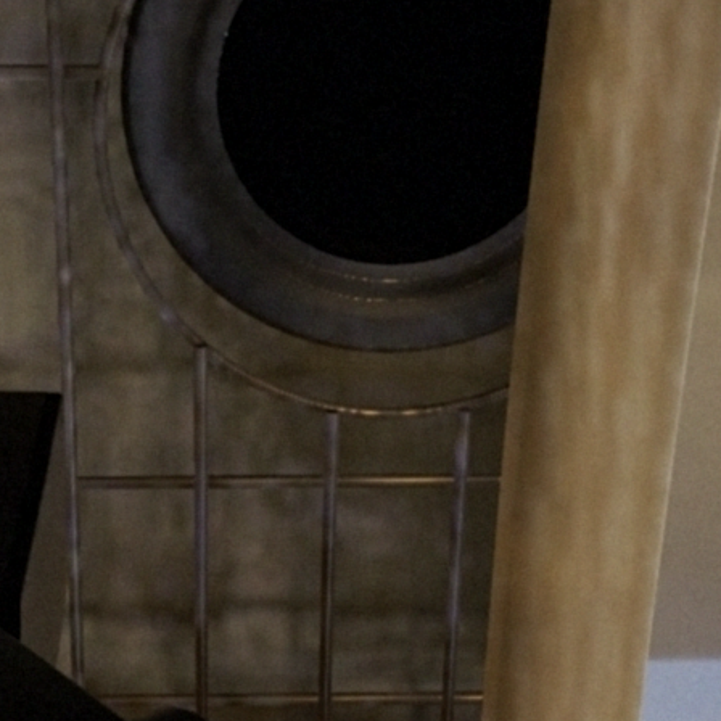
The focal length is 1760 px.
distance camera the surface at (105, 633)
A rough figure will do. About 40 centimetres.
Depth reading at the surface at (644, 644)? A rough figure will do. About 17 centimetres.
How far is it from the surface at (126, 269) over to the surface at (644, 644)? A rough figure will do. About 23 centimetres.
From where this photo was taken, how far away is the surface at (214, 108)? A rough figure will do. About 37 centimetres.
the depth at the surface at (41, 523)? A rough figure will do. About 13 centimetres.
The surface at (94, 720) and the surface at (126, 269): which is further from the camera? The surface at (126, 269).
